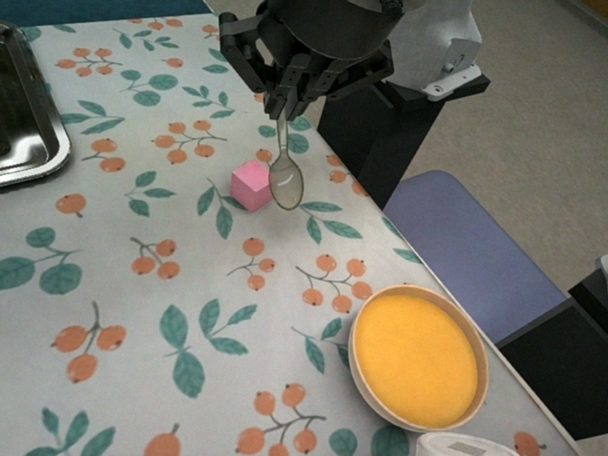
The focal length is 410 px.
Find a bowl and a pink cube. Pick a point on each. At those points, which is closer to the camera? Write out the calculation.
Bowl: pixel (401, 352), depth: about 33.5 cm
Pink cube: pixel (248, 191), depth: about 41.4 cm
Depths: 33.5 < 41.4
Closer: bowl
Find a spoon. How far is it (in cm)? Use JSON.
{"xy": [283, 176], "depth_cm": 35.8}
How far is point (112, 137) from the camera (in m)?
0.450
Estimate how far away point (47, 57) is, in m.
0.498
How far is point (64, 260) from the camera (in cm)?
35.7
